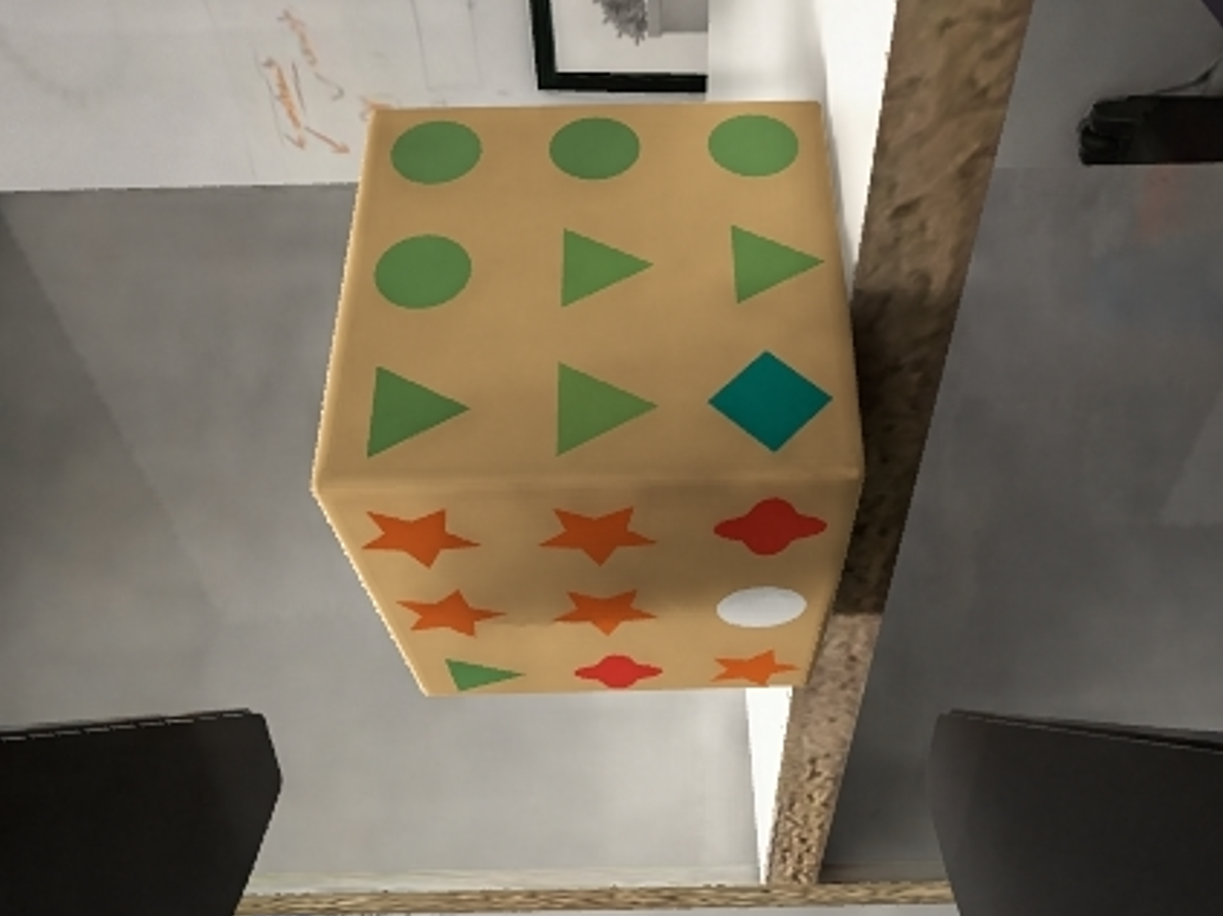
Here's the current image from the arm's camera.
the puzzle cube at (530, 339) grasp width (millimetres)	56
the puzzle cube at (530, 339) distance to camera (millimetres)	119
